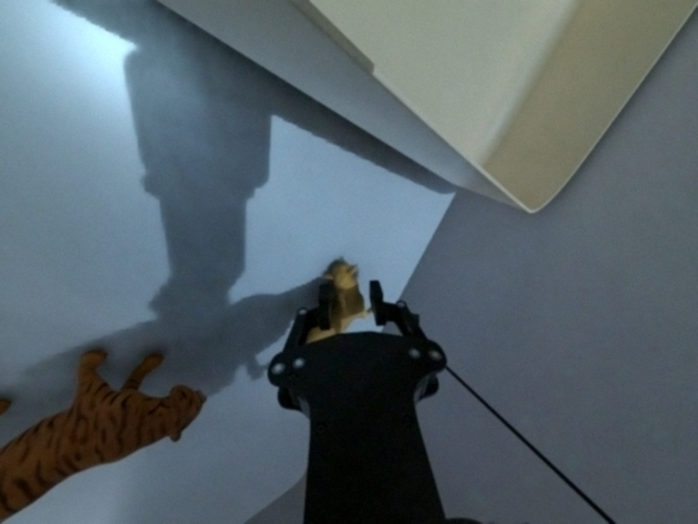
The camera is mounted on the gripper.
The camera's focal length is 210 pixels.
[INFO] range to the orange tiger toy at 24,473 (centimetres): 7.7
[INFO] the spot at pixel 503,251 camera depth (centimetres): 21.1
[INFO] depth excess of the spot at pixel 457,510 over the spot at pixel 138,381 (centimetres): 12.0
[INFO] closest between the spot at pixel 214,520 and the spot at pixel 16,412: spot at pixel 16,412
[INFO] distance camera to the spot at pixel 418,339 (centimetres): 11.8
[INFO] camera-to-spot at pixel 549,380 distance (centimetres): 18.6
